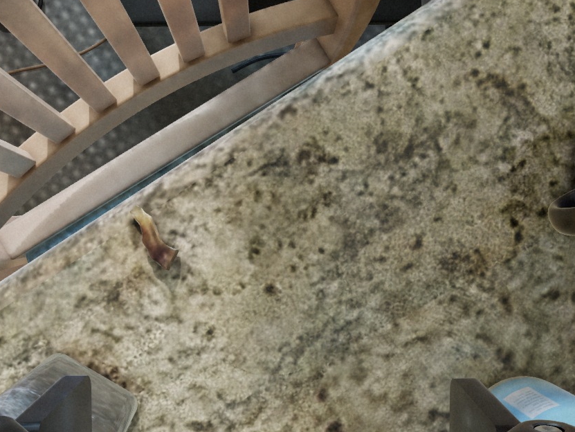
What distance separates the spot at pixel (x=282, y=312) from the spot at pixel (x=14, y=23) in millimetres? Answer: about 232 mm
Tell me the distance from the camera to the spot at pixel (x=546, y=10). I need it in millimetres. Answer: about 394 mm
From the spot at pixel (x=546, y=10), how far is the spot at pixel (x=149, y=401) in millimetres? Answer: about 318 mm
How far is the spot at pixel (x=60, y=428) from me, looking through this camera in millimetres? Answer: about 136 mm
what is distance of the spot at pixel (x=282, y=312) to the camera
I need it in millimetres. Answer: about 382 mm
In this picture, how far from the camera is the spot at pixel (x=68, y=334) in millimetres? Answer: about 372 mm
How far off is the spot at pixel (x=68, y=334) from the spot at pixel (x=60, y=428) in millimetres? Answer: about 249 mm
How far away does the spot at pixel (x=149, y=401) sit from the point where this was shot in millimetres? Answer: about 376 mm
